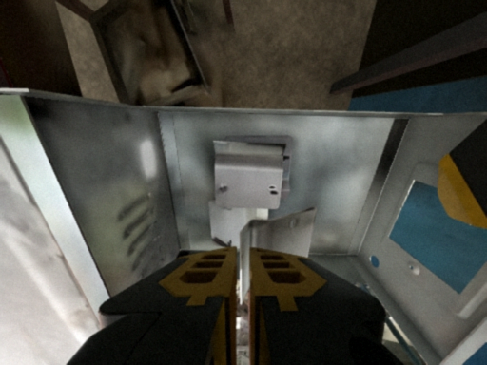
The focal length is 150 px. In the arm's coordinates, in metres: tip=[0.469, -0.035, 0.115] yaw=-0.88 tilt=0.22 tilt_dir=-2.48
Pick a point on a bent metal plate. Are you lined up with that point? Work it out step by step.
Bent metal plate: pixel (233, 169)
Where the gripper would land: (243, 207)
Offset right in the image ≈ -0.009 m
Offset up in the image ≈ 0.041 m
Image right, in the arm's axes = (cos(yaw), sin(yaw)) = (cos(-0.88), sin(-0.88)) = (0.637, -0.771)
Image up, in the arm's axes = (-sin(yaw), cos(yaw)) = (0.771, 0.637)
Move = offset right × image right + offset up × image up = -0.009 × (0.637, -0.771) + 0.041 × (0.771, 0.637) = (0.026, 0.033) m
New position = tip + move = (0.469, -0.035) + (0.026, 0.033) = (0.495, -0.002) m
Distance to move = √(0.026² + 0.033²) = 0.042 m
Lined up (within 0.02 m)? 0.042 ≥ 0.02, so no
